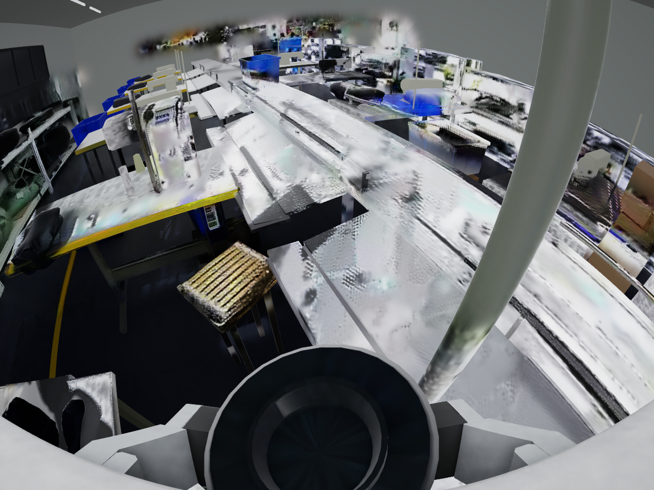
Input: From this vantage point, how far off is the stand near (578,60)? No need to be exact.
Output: 5cm
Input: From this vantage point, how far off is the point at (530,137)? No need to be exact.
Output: 8cm
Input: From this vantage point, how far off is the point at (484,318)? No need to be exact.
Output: 13cm
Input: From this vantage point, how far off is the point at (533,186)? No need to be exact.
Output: 8cm
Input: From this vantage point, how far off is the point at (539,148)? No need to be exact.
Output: 7cm
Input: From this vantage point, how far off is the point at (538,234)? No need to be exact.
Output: 9cm
